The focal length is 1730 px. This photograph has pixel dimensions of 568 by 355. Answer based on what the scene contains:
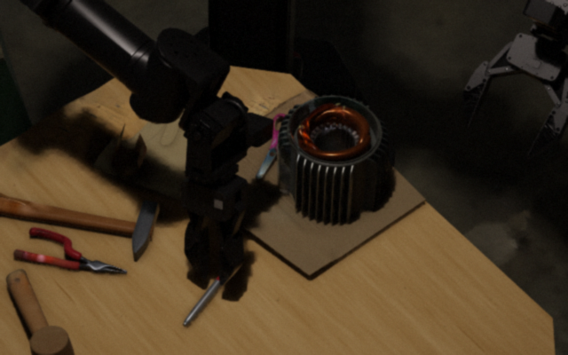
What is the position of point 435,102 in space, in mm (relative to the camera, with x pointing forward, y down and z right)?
(3794, -164, 331)

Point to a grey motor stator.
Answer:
[316, 150]

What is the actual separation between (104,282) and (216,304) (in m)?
0.170

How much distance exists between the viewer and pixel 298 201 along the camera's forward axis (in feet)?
8.603

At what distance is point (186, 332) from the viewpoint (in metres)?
2.501

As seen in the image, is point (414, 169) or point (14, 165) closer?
point (14, 165)

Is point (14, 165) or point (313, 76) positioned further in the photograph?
point (313, 76)

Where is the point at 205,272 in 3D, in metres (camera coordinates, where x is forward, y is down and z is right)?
(2.525, 0.138, -0.114)

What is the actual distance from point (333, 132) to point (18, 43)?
145.9 cm

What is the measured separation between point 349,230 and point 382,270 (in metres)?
0.084

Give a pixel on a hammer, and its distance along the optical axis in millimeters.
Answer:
(145, 233), 2578 millimeters

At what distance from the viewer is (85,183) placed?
2.665m

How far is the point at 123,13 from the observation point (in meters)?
3.959

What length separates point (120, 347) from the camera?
2.482 meters

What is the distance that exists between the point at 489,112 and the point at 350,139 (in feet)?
3.980

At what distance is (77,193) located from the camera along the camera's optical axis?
8.703ft

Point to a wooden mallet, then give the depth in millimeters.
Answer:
[59, 344], 2376 millimeters

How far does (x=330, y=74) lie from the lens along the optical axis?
3.451m

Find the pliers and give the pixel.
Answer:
(94,265)

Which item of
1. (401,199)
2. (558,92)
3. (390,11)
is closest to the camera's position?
(558,92)

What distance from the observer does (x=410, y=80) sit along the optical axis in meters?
3.834

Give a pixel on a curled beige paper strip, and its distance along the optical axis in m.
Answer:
(121, 165), 2.681 m
